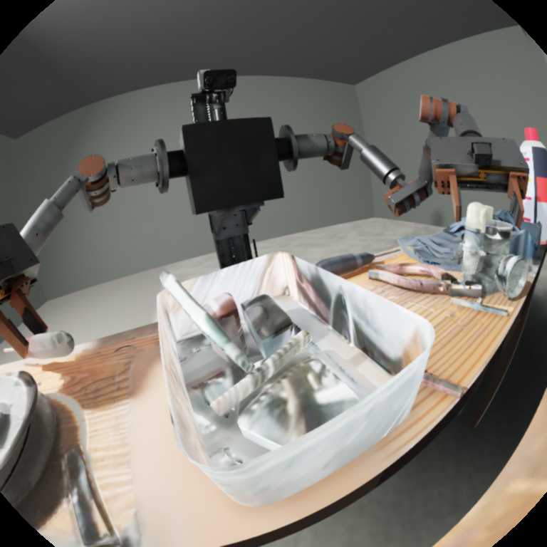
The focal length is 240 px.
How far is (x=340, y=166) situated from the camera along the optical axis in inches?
33.68

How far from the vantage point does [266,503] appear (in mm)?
69

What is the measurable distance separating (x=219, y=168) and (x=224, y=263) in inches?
18.31

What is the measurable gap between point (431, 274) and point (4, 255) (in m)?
0.50

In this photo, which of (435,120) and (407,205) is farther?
(407,205)

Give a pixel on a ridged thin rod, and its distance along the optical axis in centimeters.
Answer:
(241, 390), 11.4 centimeters

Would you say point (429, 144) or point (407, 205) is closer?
point (429, 144)

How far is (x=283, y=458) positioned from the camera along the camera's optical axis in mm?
60

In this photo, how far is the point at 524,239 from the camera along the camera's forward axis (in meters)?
0.21

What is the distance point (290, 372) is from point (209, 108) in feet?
3.35

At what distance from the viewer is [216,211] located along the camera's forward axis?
69.9 centimetres

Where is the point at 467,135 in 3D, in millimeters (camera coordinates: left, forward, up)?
(-296, 240, 210)

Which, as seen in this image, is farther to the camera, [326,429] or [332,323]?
[332,323]

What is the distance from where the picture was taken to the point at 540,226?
8.52 inches

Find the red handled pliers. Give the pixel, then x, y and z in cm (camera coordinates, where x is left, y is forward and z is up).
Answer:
(470, 290), at (-19.9, 18.6, -1.8)

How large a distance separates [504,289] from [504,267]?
0.02m

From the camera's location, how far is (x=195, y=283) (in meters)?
0.22

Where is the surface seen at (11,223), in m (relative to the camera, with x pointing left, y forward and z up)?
(0.346, 0.177, 0.065)

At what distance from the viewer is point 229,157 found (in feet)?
2.13
